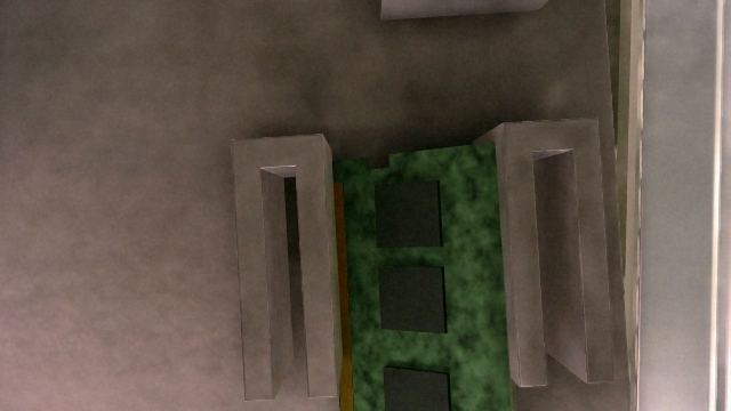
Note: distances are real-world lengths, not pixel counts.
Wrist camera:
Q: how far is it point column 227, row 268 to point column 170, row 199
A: 1.6 cm.
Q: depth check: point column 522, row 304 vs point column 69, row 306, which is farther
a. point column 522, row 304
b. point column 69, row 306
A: b
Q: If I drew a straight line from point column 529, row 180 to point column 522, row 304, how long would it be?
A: 1.6 cm.
